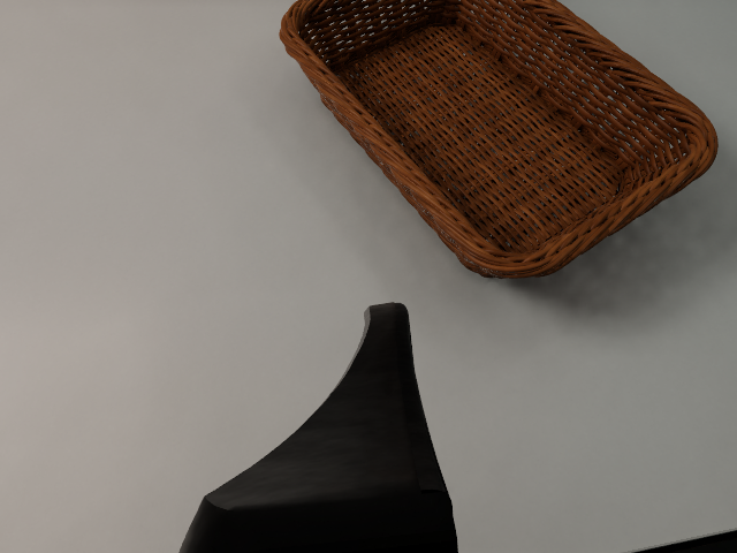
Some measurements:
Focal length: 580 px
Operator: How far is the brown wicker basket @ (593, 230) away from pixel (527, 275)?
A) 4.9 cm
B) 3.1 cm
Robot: A)
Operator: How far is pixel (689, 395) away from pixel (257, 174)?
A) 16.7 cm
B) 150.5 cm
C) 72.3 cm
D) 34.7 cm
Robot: D)
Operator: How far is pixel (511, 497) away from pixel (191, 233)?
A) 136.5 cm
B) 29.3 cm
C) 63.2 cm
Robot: B)
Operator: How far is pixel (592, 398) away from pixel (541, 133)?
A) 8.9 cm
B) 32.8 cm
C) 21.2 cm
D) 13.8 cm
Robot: C)
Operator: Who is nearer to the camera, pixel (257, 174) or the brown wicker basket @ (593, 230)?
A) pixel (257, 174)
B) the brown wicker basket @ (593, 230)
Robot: B)
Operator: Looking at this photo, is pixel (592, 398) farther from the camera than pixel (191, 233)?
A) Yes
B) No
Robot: B)
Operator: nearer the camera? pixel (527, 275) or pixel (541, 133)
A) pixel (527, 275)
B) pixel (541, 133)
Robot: A)
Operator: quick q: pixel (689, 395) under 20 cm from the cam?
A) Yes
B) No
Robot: B)
